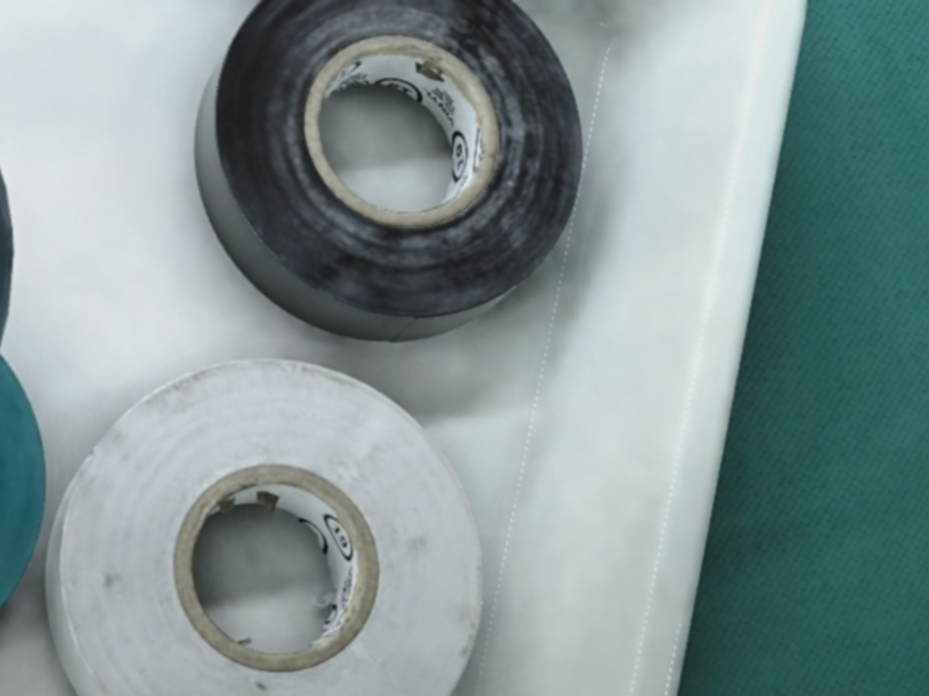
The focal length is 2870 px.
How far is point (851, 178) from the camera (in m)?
0.58
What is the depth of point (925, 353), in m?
0.58
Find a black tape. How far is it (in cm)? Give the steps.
Pixel: (252, 106)
Opposite edges: (196, 171), (581, 171)
Size in pixels = 581 - 196 = 385 px
Real size: about 7.2 cm
Depth = focal length * real size / size in pixels = 2870 * 7.2 / 385 = 53.7 cm
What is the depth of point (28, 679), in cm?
51.0
